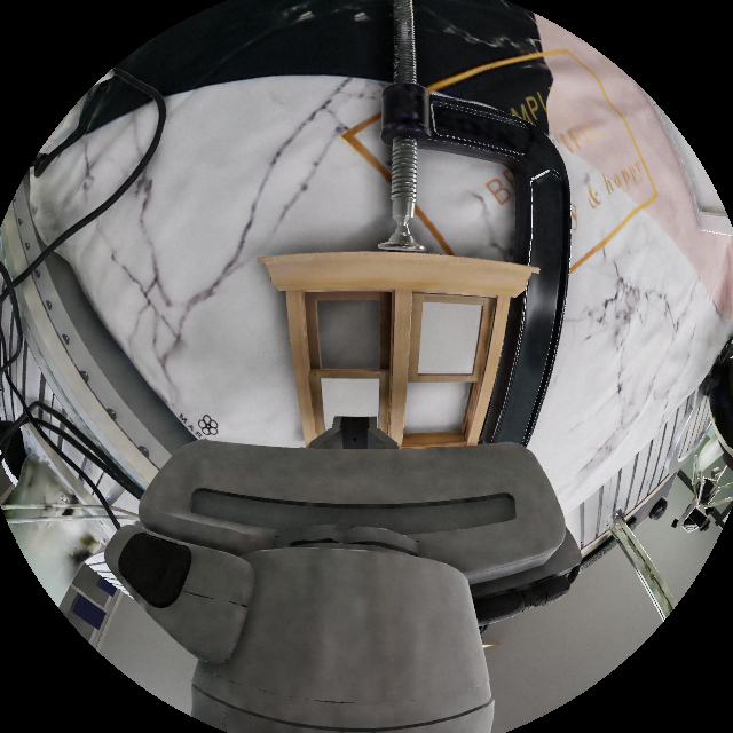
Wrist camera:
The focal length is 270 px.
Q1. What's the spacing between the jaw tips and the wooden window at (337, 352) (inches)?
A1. 2.1 inches

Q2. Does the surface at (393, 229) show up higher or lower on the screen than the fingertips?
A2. higher

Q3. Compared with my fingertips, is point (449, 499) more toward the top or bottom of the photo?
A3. bottom

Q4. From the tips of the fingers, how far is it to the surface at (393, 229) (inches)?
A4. 5.2 inches

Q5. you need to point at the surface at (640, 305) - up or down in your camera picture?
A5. up

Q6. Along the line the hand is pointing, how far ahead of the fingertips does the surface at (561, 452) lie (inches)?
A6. 0.7 inches

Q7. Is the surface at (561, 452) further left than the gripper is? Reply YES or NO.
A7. NO

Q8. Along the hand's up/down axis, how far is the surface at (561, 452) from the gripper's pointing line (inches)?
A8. down 2.5 inches

